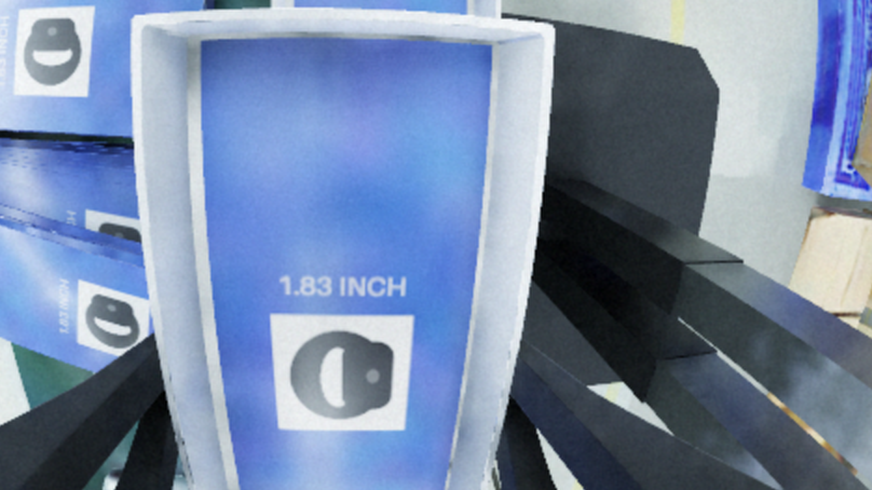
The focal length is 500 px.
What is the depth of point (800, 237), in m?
1.05
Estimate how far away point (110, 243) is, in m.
0.19
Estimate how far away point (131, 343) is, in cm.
19.7
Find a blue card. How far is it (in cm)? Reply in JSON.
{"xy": [397, 207], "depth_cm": 10.5}
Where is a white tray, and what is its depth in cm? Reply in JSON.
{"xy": [166, 168], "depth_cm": 8.9}
